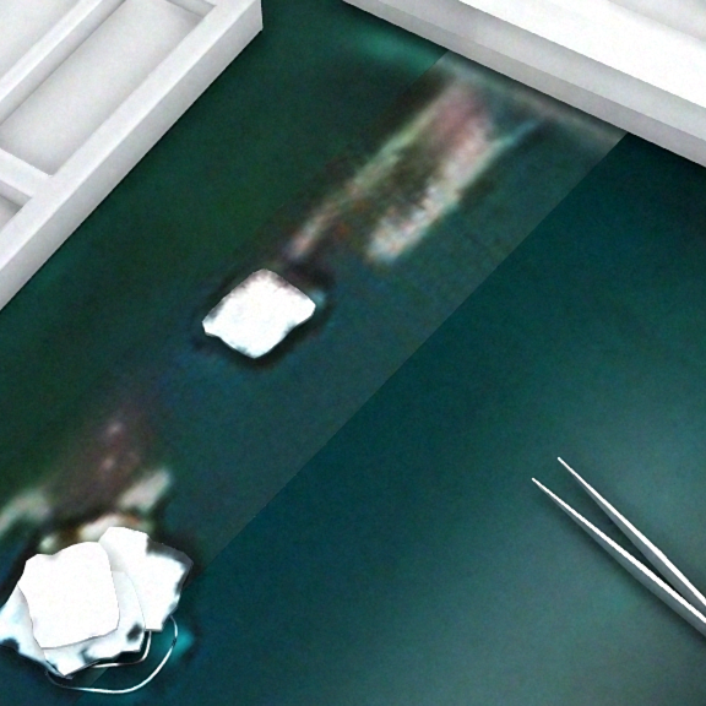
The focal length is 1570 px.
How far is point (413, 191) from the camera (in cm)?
66.9
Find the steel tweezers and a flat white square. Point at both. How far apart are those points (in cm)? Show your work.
Steel tweezers: at (702, 614), depth ≈ 55.6 cm
Flat white square: at (71, 617), depth ≈ 56.6 cm
Gap across the image ≈ 22.5 cm
Depth gap = 56.6 − 55.6 = 1.0 cm
Straight-line distance = √(gap across the image² + depth gap²) = √(22.5² + 1.0²) = 22.5 cm
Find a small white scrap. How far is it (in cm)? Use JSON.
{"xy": [7, 634], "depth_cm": 56.9}
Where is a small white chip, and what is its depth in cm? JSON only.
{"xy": [265, 326], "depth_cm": 63.4}
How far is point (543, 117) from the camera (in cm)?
68.7
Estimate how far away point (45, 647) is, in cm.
56.0
